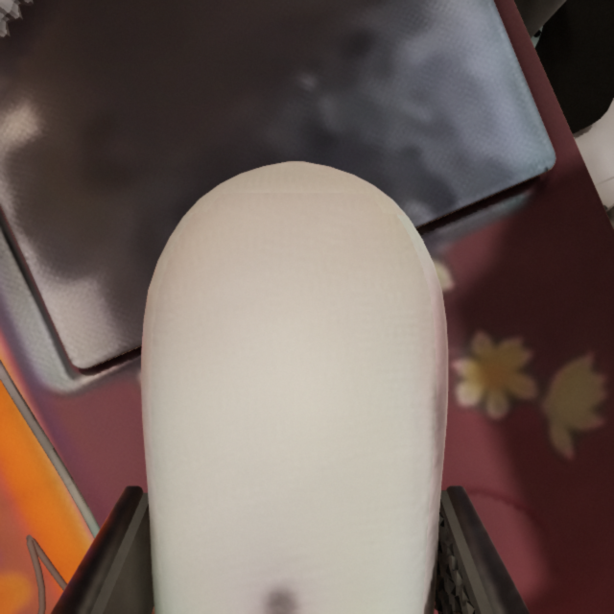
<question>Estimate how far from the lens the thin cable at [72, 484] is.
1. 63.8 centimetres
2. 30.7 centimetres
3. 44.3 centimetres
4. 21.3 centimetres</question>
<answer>4</answer>
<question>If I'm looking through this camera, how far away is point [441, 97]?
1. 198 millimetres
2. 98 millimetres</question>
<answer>1</answer>
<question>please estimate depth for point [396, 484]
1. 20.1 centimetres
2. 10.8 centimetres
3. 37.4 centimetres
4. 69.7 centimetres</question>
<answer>2</answer>
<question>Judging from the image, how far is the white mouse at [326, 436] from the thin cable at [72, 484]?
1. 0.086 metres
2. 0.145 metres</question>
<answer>2</answer>
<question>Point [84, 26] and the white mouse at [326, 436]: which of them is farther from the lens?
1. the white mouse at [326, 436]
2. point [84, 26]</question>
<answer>2</answer>
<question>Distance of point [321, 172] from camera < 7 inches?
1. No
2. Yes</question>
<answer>2</answer>
